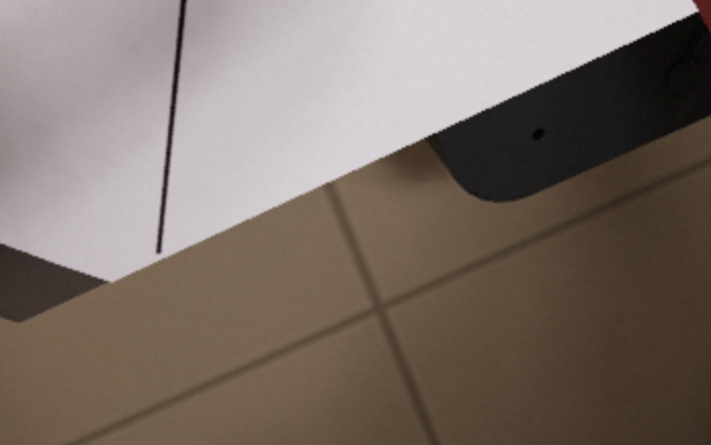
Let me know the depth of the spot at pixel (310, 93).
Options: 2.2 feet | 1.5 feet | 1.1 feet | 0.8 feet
1.1 feet
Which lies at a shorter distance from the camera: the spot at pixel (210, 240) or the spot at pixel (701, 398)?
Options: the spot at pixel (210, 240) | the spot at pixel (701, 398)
the spot at pixel (210, 240)
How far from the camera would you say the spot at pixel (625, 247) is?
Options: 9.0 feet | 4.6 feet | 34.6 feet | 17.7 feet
4.6 feet
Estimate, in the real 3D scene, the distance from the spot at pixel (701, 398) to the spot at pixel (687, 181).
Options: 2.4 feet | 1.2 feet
1.2 feet
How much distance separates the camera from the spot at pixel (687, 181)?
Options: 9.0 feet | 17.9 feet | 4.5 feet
4.5 feet
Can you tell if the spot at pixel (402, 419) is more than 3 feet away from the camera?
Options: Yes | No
Yes
